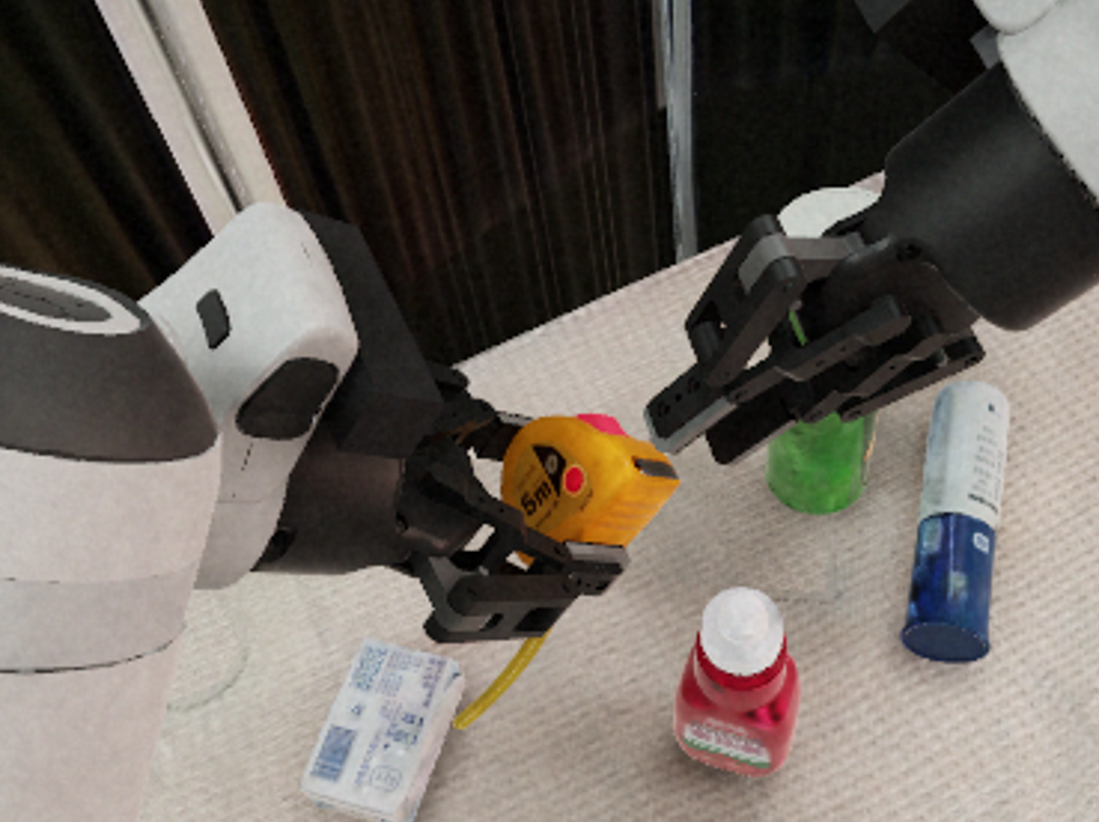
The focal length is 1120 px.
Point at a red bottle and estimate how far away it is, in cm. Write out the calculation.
Position in the image: (749, 728)
Edge pixels: (673, 695), (798, 709)
Span in pixels = sqrt((798 - 673)^2 + (709 - 695)^2) = 126 px
Actual span: about 6.2 cm
Depth = focal length * actual span / span in pixels = 1120 * 6.2 / 126 = 55.1 cm
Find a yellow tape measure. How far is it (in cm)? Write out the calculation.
Position in the image: (591, 457)
Edge pixels: (521, 430), (643, 527)
Span in pixels = sqrt((643 - 521)^2 + (527 - 430)^2) = 156 px
Actual span: about 7.0 cm
Depth = focal length * actual span / span in pixels = 1120 * 7.0 / 156 = 50.3 cm
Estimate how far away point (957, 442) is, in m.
0.669
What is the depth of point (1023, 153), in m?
0.320
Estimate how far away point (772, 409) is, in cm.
43.4
